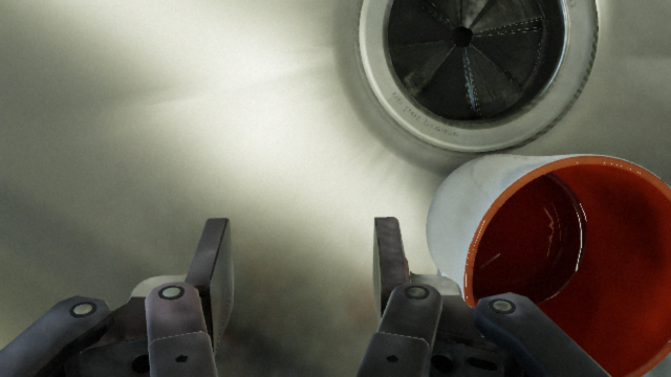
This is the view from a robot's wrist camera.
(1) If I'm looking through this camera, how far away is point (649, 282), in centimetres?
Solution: about 30.0 centimetres
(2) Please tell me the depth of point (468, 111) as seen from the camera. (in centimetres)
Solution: about 39.8 centimetres
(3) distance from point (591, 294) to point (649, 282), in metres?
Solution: about 0.035 metres
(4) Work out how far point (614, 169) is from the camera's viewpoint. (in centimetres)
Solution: about 27.3 centimetres
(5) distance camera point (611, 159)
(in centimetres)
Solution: about 26.5 centimetres
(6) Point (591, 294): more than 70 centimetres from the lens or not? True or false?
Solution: false
